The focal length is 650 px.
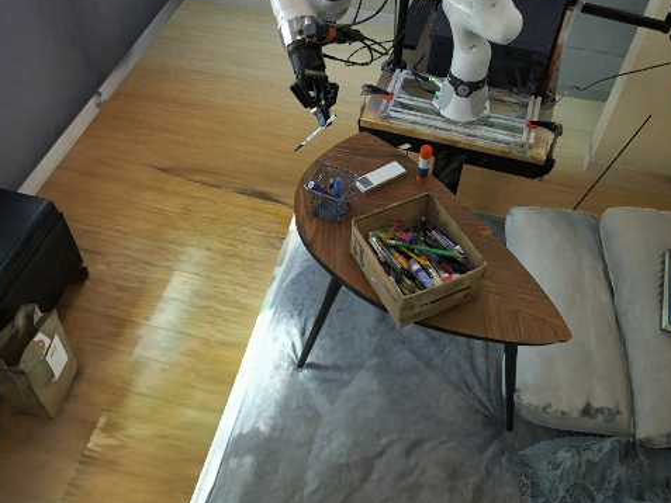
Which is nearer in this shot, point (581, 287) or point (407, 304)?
point (407, 304)

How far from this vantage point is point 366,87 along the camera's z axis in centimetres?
214.1

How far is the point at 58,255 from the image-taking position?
2405 millimetres

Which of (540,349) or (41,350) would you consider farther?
(41,350)

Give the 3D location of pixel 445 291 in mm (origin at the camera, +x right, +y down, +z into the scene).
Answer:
(220, 80, 1307)

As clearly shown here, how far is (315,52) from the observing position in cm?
137.6

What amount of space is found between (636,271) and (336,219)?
0.832 meters

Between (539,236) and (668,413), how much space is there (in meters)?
0.582

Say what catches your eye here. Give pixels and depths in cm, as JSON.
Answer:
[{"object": "paper bag", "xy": [34, 385], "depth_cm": 204.2}, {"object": "white remote", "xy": [373, 176], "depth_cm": 161.2}, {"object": "cardboard box", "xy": [370, 264], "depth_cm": 135.5}, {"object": "grey mesh pen cup", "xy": [322, 214], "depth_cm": 154.6}, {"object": "long cushion", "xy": [642, 263], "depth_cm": 173.5}]

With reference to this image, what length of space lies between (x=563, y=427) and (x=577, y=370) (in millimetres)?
146

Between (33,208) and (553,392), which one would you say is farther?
(33,208)

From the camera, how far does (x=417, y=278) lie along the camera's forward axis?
4.543 ft

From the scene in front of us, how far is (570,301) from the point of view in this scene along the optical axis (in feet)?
5.700

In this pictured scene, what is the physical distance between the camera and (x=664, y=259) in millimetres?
1741

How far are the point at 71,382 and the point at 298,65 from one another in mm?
1547

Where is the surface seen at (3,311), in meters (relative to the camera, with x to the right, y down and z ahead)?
(-1.103, 0.199, 2.146)

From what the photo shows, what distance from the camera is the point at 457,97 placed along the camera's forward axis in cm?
201.6

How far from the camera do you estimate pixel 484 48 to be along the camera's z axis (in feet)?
6.289
